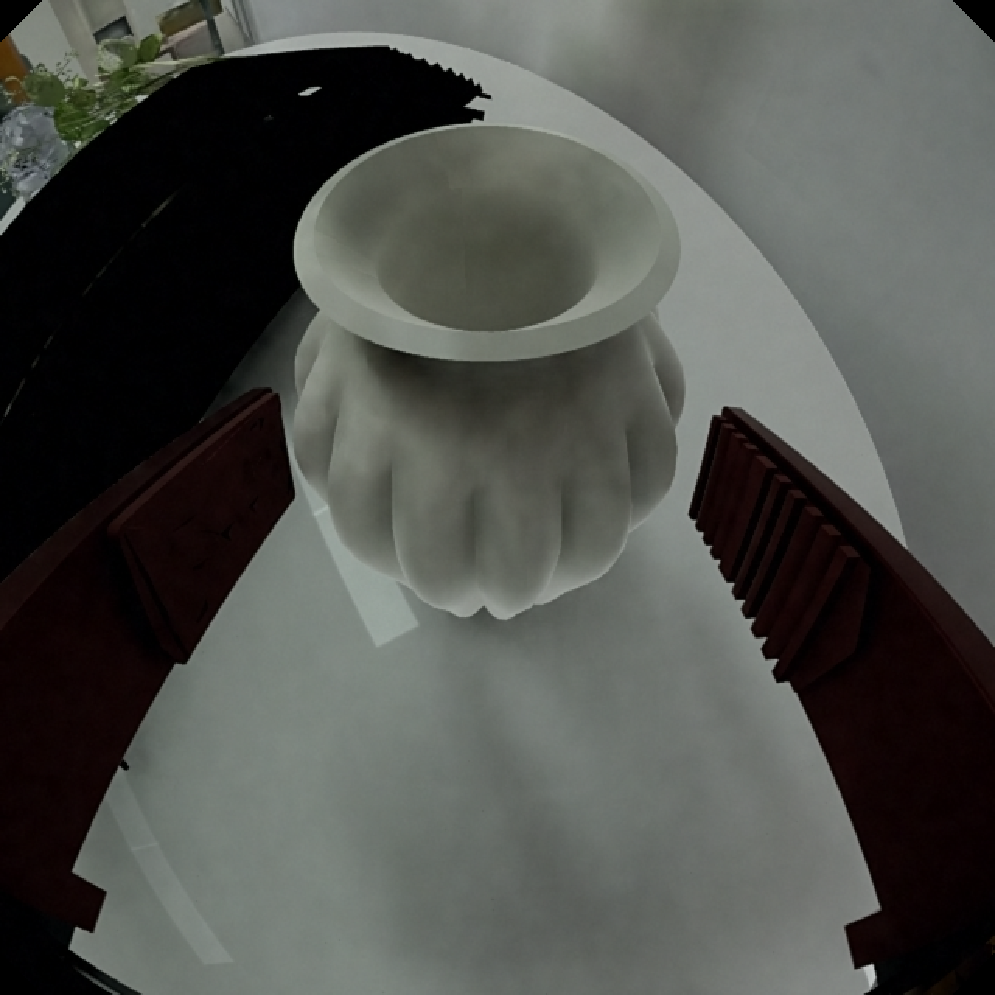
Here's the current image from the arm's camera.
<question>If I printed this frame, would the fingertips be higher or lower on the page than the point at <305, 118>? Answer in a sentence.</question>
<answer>The fingertips are lower in the frame.</answer>
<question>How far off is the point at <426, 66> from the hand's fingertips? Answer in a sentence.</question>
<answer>Measured at the fingertips, my distance to the point at <426, 66> is 8.4 inches.</answer>
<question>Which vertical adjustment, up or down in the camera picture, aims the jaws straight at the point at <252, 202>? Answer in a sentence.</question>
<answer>For pointing at the point at <252, 202>, the required shift in the wrist image is up.</answer>
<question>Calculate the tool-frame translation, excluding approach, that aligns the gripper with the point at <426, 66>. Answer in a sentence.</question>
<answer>Aligning the claw with the point at <426, 66> in the end effector's frame takes 1.4 inches left and 5.3 inches up.</answer>
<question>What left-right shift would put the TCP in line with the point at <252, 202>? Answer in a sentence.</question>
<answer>Seen from the wrist camera, the point at <252, 202> is offset from the fingertips by 3.3 inches left.</answer>
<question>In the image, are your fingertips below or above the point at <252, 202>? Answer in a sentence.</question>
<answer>The fingertips appear below the point at <252, 202> in the image.</answer>
